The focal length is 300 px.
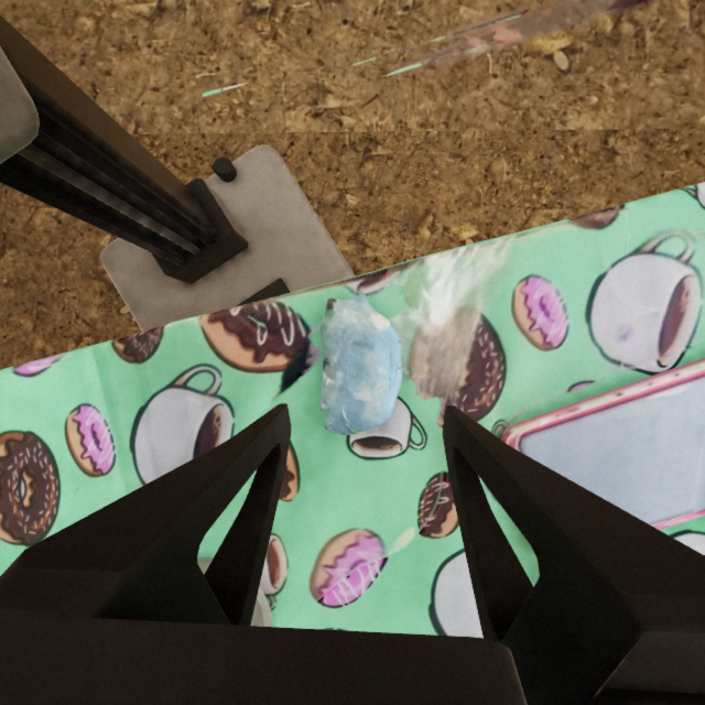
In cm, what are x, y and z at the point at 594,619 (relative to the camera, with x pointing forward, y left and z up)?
(4.3, -3.4, -3.8)

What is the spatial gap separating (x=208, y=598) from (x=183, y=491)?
0.024 metres

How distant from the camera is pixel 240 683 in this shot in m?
0.033

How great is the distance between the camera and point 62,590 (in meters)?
0.040

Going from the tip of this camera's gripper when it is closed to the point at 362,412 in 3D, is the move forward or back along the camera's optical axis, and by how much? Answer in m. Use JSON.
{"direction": "forward", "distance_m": 0.053}

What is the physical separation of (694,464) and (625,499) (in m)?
0.044

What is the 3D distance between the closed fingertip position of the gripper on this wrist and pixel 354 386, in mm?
51

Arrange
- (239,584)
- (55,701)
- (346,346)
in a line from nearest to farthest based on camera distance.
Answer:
(55,701)
(239,584)
(346,346)

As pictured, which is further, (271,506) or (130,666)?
(271,506)

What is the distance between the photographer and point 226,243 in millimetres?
586

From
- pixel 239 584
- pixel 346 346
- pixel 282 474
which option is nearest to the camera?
pixel 239 584

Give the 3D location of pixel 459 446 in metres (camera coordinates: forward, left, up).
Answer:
(0.096, -0.034, -0.030)

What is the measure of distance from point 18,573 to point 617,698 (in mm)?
88

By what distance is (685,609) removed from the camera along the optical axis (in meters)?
0.037

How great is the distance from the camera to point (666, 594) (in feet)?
0.126

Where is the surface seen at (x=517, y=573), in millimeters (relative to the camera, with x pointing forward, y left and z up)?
(83, -45, -60)

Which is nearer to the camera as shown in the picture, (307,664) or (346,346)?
(307,664)

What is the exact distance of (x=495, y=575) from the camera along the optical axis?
8.2 cm

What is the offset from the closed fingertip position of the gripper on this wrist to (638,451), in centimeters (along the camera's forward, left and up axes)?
(5.9, -16.1, -3.3)

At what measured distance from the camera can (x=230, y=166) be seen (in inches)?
24.42

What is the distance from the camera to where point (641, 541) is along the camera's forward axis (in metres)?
0.047

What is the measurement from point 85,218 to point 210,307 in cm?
28.7

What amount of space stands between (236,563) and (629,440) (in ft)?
0.705

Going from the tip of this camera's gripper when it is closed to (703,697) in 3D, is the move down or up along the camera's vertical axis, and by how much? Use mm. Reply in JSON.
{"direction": "down", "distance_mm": 26}

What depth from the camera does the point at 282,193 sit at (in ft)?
2.111

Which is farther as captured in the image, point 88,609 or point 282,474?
point 282,474

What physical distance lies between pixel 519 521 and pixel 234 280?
26.76 inches
